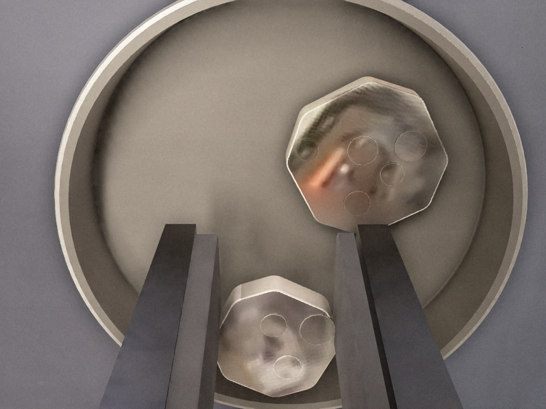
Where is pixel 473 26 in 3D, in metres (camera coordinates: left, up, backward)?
(-0.030, 0.027, -0.101)

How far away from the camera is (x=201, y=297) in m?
0.077

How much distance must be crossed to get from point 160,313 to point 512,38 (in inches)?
2.65

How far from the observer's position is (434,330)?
110 mm

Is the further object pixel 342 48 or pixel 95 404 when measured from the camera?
pixel 95 404

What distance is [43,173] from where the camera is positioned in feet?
0.361

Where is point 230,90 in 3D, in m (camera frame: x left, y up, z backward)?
(0.007, 0.017, -0.103)

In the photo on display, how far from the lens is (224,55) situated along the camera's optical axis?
3.97 inches

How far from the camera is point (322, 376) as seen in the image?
0.116 m

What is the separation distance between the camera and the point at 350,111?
0.099m

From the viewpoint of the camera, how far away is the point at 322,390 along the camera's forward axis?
0.112 meters

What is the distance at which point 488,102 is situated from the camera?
0.299 ft

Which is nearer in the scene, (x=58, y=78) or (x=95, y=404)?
(x=58, y=78)

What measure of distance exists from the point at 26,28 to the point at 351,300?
0.065 meters

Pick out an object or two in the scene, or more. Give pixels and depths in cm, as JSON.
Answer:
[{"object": "octagonal watch component", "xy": [392, 138], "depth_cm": 10.0}, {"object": "small octagonal disc", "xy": [264, 315], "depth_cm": 9.1}]

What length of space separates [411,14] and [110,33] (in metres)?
0.045
